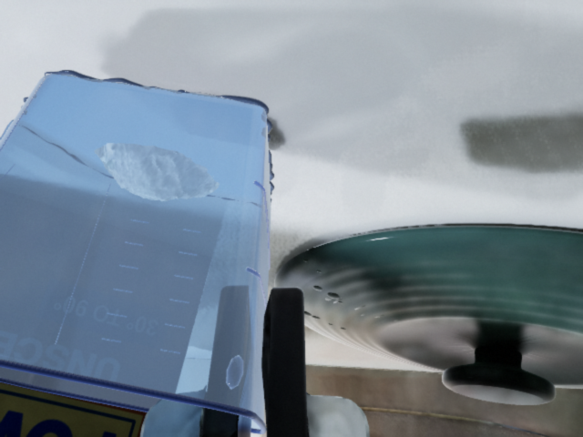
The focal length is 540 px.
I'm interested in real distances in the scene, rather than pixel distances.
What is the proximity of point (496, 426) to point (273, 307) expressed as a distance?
34.7 centimetres

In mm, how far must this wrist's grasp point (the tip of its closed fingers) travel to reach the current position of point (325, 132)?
57

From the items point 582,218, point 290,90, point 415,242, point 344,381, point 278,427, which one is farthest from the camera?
point 344,381

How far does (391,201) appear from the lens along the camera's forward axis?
0.19 meters

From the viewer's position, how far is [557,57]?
0.381 feet

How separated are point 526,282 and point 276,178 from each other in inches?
4.00

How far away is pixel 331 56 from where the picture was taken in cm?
13.0

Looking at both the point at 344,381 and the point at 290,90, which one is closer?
the point at 290,90

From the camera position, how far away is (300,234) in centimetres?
23.1

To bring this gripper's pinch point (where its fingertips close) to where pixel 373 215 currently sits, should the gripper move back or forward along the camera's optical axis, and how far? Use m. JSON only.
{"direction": "forward", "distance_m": 0.069}

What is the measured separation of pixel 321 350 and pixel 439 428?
0.11m

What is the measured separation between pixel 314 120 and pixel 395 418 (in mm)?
361

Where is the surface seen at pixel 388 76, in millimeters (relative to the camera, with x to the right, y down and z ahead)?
(24, -35, 132)

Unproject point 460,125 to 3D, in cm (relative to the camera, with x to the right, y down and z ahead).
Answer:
(4.5, -2.5, 14.3)

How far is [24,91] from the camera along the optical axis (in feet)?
0.56

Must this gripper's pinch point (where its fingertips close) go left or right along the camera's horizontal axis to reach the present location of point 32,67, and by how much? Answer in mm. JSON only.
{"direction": "left", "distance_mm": 69}

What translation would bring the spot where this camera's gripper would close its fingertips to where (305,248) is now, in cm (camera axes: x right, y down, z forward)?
(1.4, -0.9, 11.2)

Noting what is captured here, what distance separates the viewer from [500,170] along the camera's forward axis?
15.9cm

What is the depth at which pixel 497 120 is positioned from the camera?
13.9 centimetres

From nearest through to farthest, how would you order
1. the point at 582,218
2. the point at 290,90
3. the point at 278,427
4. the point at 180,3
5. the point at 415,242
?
the point at 278,427
the point at 180,3
the point at 290,90
the point at 582,218
the point at 415,242

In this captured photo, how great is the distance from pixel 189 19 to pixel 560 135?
98 mm

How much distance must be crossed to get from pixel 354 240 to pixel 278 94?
87mm

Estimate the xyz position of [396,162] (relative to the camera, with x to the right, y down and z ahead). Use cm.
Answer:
(3.2, -1.7, 16.6)

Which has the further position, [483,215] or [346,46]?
[483,215]

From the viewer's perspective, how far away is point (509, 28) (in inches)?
4.40

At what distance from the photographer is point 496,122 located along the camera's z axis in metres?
0.14

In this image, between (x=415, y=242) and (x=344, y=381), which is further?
(x=344, y=381)
